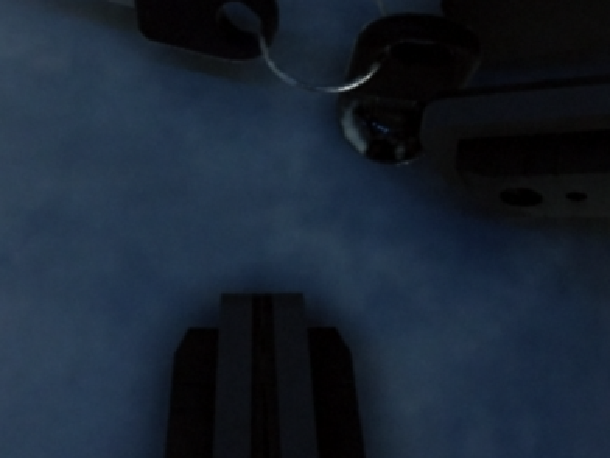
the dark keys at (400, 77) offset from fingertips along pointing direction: 3.8 cm
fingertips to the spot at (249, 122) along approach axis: 4.9 cm
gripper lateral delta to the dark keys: right 2.4 cm
